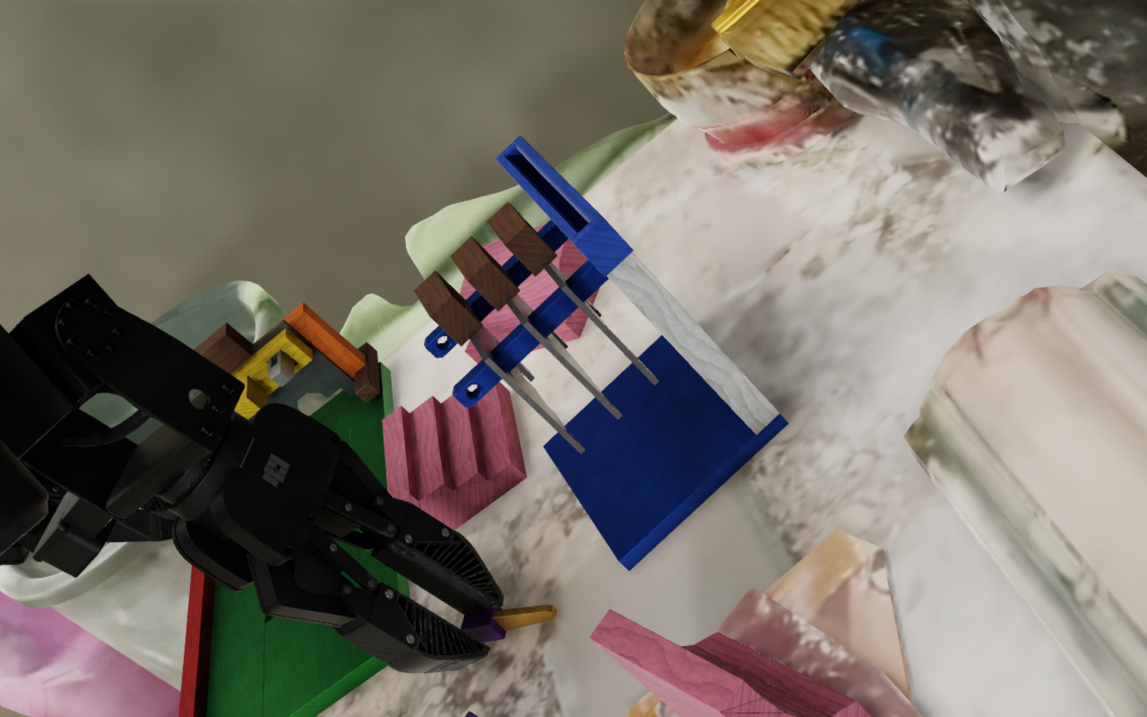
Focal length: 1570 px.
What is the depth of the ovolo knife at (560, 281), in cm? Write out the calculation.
Actual span ≈ 11.5 cm
Edge pixels: (496, 212), (656, 383)
Apparent span = √((656 − 496)² + (383 − 212)²) = 234 px
Distance = focal length × actual span / apparent span = 1570 × 11.5 / 234 = 77.2 cm
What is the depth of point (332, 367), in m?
1.07
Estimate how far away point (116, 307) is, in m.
0.70
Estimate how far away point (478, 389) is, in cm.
76.4
